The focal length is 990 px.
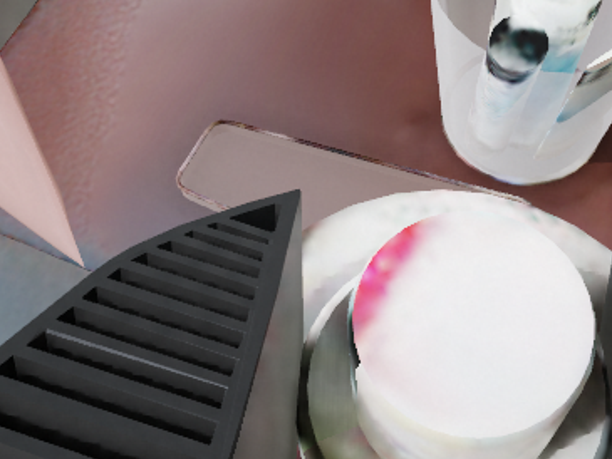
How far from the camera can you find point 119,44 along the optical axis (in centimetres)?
38.3

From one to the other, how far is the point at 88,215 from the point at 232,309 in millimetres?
281

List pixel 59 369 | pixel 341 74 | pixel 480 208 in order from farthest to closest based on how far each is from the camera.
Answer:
1. pixel 341 74
2. pixel 480 208
3. pixel 59 369

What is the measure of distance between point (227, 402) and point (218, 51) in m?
0.322

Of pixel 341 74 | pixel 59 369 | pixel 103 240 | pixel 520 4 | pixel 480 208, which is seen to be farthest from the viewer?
pixel 341 74

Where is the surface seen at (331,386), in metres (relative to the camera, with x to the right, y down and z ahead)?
(0.003, 0.016, 0.099)

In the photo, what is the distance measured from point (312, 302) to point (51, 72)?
0.945 feet

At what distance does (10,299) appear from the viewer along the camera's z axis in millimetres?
339

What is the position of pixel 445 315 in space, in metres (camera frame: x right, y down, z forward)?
(0.011, 0.007, 0.081)

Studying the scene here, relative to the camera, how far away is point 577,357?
78 mm

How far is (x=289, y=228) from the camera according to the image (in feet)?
0.292

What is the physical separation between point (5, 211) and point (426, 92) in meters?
0.157

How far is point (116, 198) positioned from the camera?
0.354 meters

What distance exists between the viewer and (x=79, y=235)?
0.348m

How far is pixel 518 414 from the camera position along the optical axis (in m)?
0.077

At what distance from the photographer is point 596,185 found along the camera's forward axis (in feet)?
1.126

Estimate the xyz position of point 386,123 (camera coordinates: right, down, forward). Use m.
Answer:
(0.029, -0.039, 0.360)

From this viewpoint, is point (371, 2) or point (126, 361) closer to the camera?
point (126, 361)

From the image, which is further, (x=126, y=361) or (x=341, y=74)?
(x=341, y=74)

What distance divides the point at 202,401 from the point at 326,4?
12.98 inches

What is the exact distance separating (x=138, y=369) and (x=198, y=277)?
13mm

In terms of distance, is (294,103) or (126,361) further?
(294,103)

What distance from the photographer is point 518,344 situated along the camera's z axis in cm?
7.9
